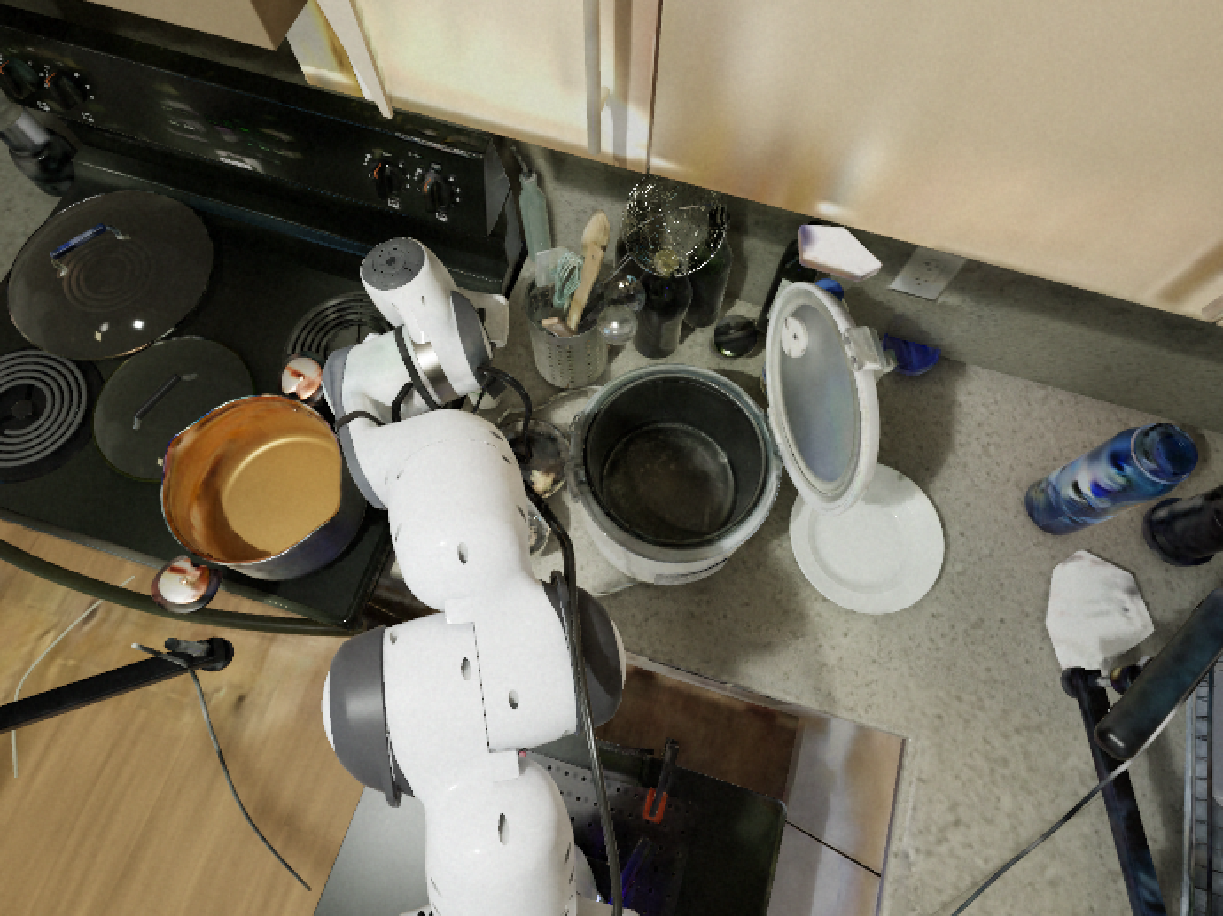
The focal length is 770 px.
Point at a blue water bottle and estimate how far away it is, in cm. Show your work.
Pixel: (1142, 468)
Endpoints: (1095, 446), (1127, 509)
Size in the image = sqrt((1127 - 1095)^2 + (509 - 446)^2) = 71 px
Actual size ≈ 9.2 cm
Depth = focal length * actual size / size in the image = 770 * 9.2 / 71 = 99.8 cm
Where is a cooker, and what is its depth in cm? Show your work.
Pixel: (821, 346)
Endpoints: (584, 522), (896, 356)
Size in the image = sqrt((896 - 584)^2 + (522 - 356)^2) = 353 px
Actual size ≈ 42.1 cm
Depth = focal length * actual size / size in the image = 770 * 42.1 / 353 = 91.8 cm
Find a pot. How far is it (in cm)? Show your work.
Pixel: (263, 461)
Endpoints: (233, 400), (285, 579)
Size in the image = sqrt((285 - 233)^2 + (579 - 400)^2) = 186 px
Actual size ≈ 24.9 cm
Depth = focal length * actual size / size in the image = 770 * 24.9 / 186 = 103.1 cm
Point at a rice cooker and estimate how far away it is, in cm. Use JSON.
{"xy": [646, 458], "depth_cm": 112.9}
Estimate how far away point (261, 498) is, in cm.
111.0
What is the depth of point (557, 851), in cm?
52.6
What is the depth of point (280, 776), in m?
1.835
